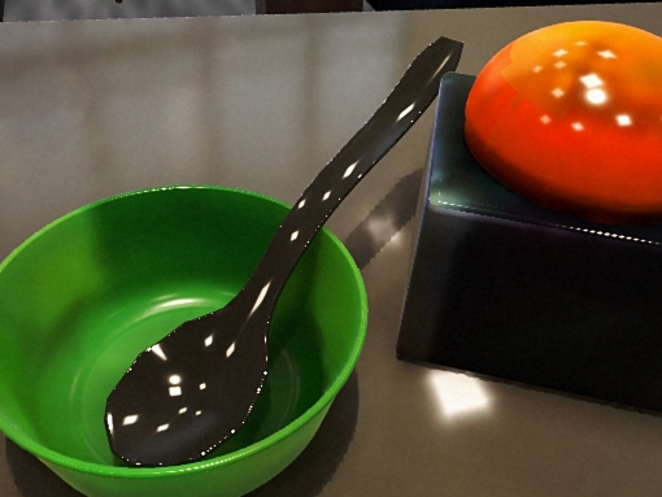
Depth to the black spoon at (204,409), please. Answer in cm. Round it.
=> Approximately 21 cm.
The push button at (605,125) is how far from the camera? Answer in cm. Round it.
=> 18 cm, roughly.
Estimate the real-world distance between the push button at (605,125) and the black spoon at (204,409). Answer in cm. Round it.
=> About 15 cm.
Depth of the surface at (544,155) from the viewer? Answer in cm. Round it.
=> It's 19 cm away.
Checking: how far is the surface at (65,48) from the surface at (331,489)? Answer in cm. Round it.
=> roughly 36 cm
Is the surface at (65,48) nearer the camera than the surface at (161,274), or is it the reverse?
=> The surface at (161,274) is nearer the lens.
From where this photo was taken, how far away is the surface at (155,143)? Answer in cm. Round it.
=> The camera is 35 cm from the surface at (155,143).
